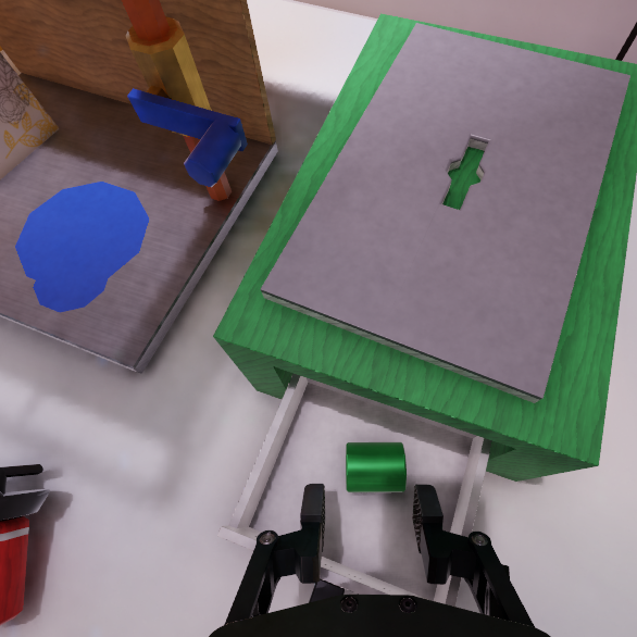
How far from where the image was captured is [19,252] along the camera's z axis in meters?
0.269

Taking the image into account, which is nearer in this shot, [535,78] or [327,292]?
[327,292]

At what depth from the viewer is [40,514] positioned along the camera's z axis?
20.6 centimetres

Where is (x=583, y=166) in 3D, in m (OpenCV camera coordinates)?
(0.115, -0.065, 0.173)

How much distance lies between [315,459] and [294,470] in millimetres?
12

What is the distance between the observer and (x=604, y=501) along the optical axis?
7.20 inches

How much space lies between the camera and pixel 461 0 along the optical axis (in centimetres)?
33.3

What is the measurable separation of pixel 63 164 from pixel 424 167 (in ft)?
0.835

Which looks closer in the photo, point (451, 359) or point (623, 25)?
point (451, 359)

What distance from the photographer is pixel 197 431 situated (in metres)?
0.218

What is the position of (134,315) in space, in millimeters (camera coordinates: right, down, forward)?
(-106, 0, 241)

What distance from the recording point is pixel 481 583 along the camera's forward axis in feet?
0.392

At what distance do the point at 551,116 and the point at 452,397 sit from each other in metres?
0.143

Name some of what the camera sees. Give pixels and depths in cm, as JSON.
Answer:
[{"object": "thin grey panel", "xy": [554, 124], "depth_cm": 18.5}, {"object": "small green cylinder", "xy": [374, 465], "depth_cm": 17.0}]

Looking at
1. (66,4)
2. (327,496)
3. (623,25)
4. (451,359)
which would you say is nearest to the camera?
(451,359)

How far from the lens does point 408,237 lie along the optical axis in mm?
164

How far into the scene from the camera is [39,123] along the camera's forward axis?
0.997 feet

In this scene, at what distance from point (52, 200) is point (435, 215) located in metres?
0.255
